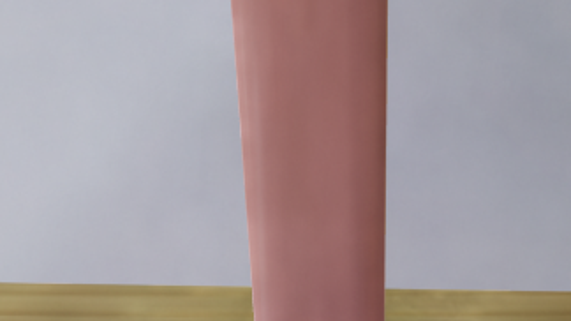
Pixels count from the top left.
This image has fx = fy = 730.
the thick pink hanger at (300, 145) distance from lens: 3 inches
closer to camera (point (152, 302) vs point (381, 249)): point (381, 249)
point (83, 313) distance from lens: 6 inches
the thick pink hanger at (300, 145) / point (74, 291) distance: 4 inches
point (74, 291) distance to camera: 6 inches
lens-to-point (288, 223) distance: 3 inches
dist point (288, 223) to point (83, 313): 3 inches
point (23, 302) vs point (342, 205) depth delta: 3 inches
